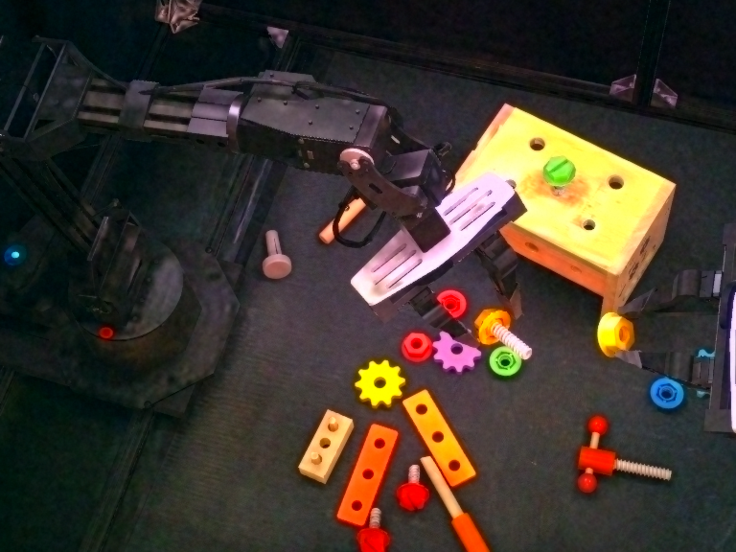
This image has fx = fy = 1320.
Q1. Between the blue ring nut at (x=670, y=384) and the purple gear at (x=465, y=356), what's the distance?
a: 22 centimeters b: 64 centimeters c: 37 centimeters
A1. a: 22 centimeters

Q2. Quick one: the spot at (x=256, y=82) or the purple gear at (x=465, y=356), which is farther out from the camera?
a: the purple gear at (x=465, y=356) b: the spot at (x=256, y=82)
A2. a: the purple gear at (x=465, y=356)

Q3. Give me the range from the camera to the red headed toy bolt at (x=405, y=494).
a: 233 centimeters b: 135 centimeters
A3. b: 135 centimeters

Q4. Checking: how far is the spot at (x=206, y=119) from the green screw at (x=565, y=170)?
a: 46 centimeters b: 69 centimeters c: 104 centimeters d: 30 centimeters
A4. a: 46 centimeters

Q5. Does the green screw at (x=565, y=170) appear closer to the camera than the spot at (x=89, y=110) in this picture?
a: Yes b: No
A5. b: No

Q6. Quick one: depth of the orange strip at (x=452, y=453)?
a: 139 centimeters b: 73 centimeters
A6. a: 139 centimeters

